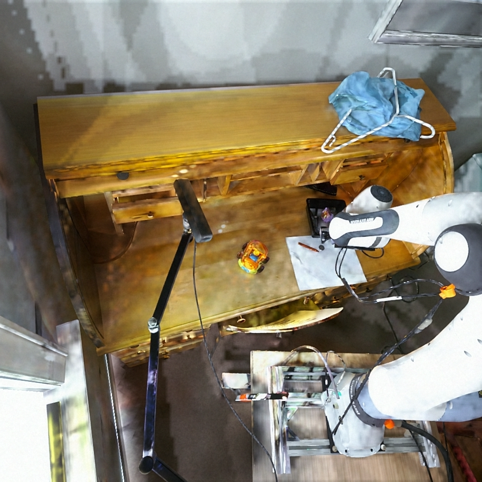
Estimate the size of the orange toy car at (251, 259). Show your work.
Physical span: about 11.9 cm
Opposite edges: (244, 270), (262, 243)
Span in the image = sqrt((262 - 244)^2 + (270 - 243)^2) = 32 px
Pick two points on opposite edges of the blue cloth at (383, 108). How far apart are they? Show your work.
Physical span: about 29.7 cm
Opposite edges: (329, 95), (420, 117)
Span in the image = sqrt((420 - 329)^2 + (117 - 95)^2) = 94 px
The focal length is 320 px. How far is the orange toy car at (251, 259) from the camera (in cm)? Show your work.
Depth = focal length * physical span / span in the image = 320 * 11.9 / 32 = 119.0 cm
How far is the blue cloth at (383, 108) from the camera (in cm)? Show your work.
Depth = focal length * physical span / span in the image = 320 * 29.7 / 94 = 101.1 cm
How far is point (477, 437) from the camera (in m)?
1.417
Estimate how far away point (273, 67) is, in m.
0.961
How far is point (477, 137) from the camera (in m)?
1.831
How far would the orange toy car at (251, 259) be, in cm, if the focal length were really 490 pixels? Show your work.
Depth = focal length * physical span / span in the image = 490 * 11.9 / 32 = 182.2 cm
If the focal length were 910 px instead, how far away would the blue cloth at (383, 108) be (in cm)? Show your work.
Depth = focal length * physical span / span in the image = 910 * 29.7 / 94 = 287.5 cm
